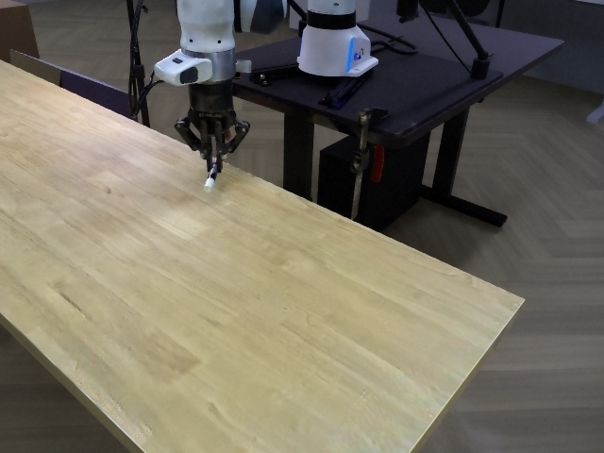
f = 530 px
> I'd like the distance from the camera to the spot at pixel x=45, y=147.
Estimated at 112.1 cm.
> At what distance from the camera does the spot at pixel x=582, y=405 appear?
About 146.9 cm from the camera.
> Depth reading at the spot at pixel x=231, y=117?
The camera is 92.1 cm from the spot at pixel x=231, y=117.
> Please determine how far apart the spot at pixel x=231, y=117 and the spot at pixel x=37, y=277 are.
I'd say 40.0 cm.
